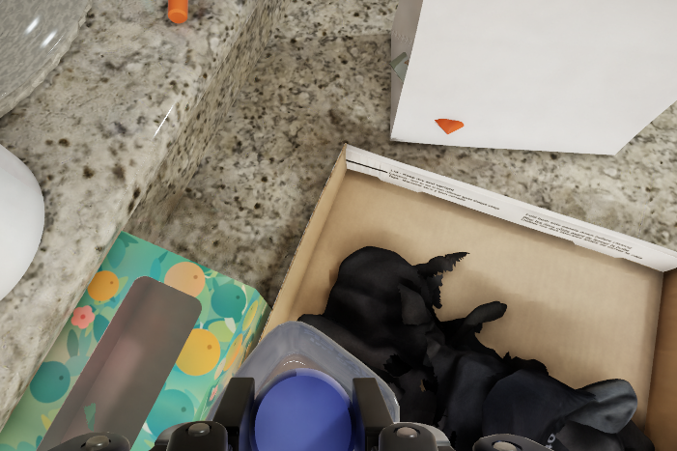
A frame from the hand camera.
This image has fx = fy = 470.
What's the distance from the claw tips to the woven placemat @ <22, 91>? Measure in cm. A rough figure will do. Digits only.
37

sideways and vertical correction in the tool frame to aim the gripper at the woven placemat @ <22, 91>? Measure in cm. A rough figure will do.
23 left, then 16 up

